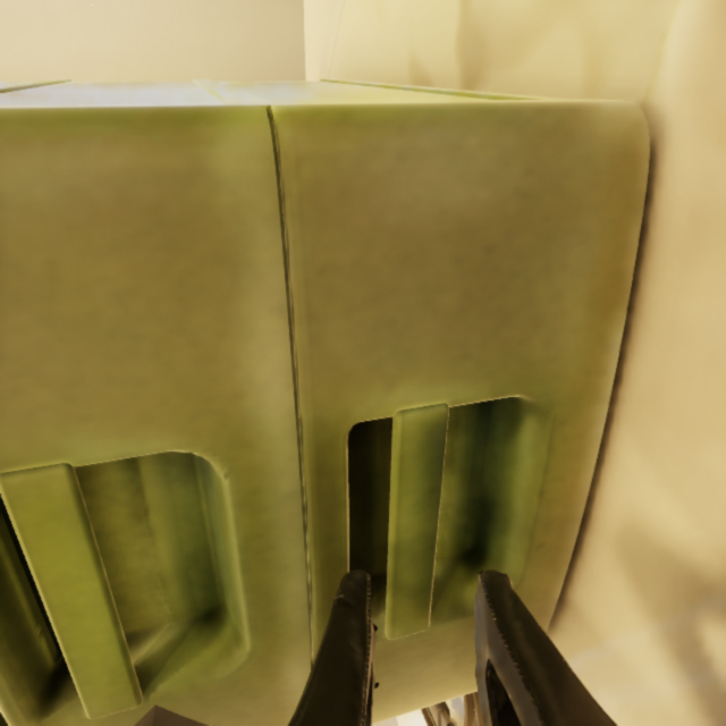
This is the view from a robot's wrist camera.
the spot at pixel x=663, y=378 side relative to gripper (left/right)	Right
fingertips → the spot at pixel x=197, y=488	4.8 centimeters
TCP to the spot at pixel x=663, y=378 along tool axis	1.9 centimeters
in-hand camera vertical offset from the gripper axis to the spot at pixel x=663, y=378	Up: 3.6 centimeters
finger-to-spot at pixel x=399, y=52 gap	18.1 centimeters
